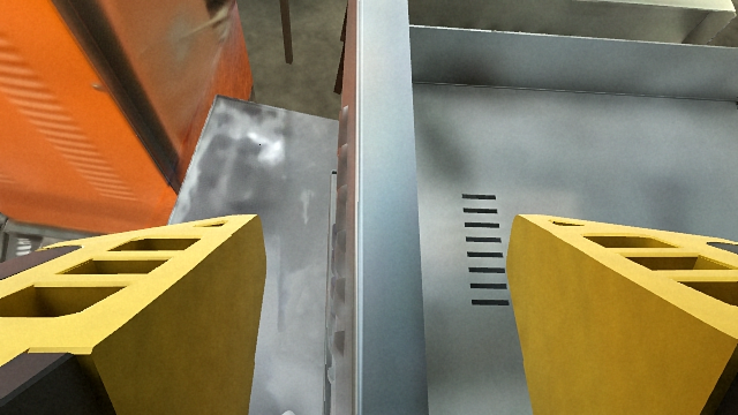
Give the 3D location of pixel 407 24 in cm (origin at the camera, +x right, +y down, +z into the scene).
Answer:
(0.9, -4.4, 11.2)

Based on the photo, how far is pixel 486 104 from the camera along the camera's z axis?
22.3 cm

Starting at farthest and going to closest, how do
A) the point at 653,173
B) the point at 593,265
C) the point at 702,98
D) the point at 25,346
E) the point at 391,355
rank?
the point at 702,98 > the point at 653,173 > the point at 391,355 > the point at 593,265 > the point at 25,346

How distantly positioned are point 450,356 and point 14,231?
3.980 ft

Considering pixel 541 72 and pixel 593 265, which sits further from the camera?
pixel 541 72

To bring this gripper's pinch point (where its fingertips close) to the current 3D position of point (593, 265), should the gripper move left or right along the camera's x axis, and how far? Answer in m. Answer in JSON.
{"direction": "right", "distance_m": 0.025}

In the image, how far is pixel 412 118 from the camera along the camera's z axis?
101mm

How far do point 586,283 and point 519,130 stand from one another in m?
0.168

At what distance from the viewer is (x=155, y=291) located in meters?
0.049

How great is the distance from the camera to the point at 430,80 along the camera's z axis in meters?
0.223

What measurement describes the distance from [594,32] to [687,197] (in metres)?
0.094

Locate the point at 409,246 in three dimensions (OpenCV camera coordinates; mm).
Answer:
(8, 7, 89)

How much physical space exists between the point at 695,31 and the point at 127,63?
2.017 ft

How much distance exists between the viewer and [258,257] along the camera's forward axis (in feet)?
0.310

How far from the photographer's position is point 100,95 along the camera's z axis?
580 millimetres

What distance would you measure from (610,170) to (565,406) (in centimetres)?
17.3

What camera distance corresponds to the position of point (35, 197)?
930mm

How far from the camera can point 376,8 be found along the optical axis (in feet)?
0.372

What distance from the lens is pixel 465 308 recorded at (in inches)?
7.16

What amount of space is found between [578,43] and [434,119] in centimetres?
6.8

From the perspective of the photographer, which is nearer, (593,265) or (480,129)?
(593,265)

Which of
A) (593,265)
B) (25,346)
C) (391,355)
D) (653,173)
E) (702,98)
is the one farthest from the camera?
(702,98)

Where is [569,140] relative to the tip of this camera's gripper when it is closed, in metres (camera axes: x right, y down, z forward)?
(0.090, -0.037, 0.120)

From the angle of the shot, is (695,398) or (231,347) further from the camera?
(231,347)

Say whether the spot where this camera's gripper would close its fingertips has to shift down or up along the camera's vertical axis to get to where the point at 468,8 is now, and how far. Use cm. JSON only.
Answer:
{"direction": "up", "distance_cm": 10.1}

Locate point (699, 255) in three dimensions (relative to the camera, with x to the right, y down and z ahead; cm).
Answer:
(4.4, 0.6, 6.2)

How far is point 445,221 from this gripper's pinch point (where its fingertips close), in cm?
10.1
